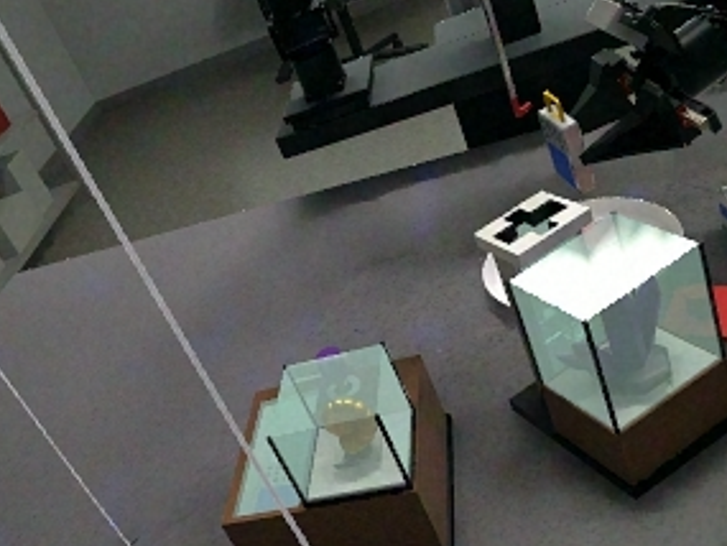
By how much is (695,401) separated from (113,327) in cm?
76.3

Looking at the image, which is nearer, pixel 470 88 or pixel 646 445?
pixel 646 445

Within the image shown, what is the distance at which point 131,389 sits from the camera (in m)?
0.99

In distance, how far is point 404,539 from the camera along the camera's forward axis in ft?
2.05

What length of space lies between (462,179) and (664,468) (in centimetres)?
56.0

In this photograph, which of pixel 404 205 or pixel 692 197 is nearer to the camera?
pixel 692 197

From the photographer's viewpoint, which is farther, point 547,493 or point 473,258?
point 473,258

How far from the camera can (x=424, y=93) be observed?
1.11 metres

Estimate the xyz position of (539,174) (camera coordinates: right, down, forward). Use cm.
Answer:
(20.9, -11.8, 106.4)

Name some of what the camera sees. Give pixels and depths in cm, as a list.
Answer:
- tall case (621, 368): 58.5 cm
- cartridge (570, 149): 77.2 cm

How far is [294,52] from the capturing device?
1.11m

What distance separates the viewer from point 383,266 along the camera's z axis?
101.7 cm

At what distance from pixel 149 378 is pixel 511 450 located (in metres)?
0.47

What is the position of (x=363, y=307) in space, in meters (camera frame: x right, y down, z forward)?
(-0.001, 0.038, 0.961)

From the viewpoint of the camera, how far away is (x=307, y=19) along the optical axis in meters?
1.06

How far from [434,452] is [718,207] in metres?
0.41

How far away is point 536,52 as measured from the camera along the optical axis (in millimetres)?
1073

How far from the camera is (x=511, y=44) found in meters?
1.11
